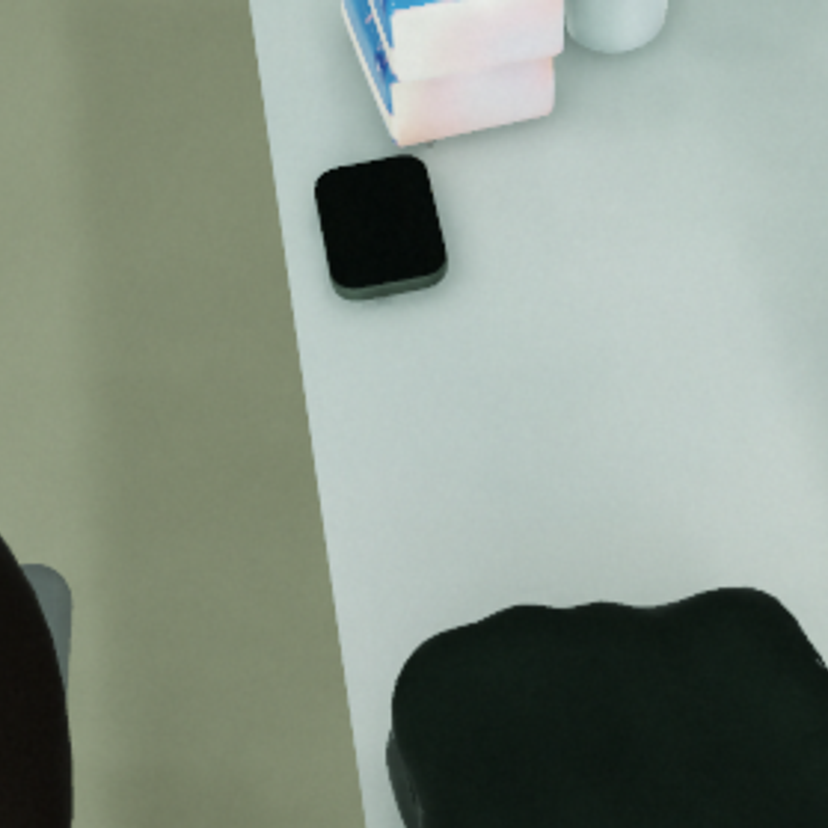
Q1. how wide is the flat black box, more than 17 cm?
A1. No.

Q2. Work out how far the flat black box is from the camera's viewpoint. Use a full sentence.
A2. The image puts the flat black box at a depth of 112 cm.

